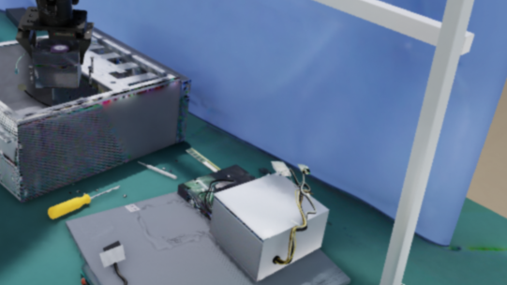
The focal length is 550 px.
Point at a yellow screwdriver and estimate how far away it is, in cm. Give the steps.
Position in the image: (69, 206)
Edges: (48, 214), (119, 186)
Apparent size = √((119 - 48)² + (214 - 186)²) = 76 px
Actual size ≈ 13.8 cm
Distance from the camera = focal length · actual size / apparent size = 550 · 13.8 / 76 = 99.9 cm
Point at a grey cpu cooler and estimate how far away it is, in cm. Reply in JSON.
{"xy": [62, 65], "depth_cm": 101.8}
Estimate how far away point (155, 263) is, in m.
0.89
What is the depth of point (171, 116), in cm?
120.2
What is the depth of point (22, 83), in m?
1.27
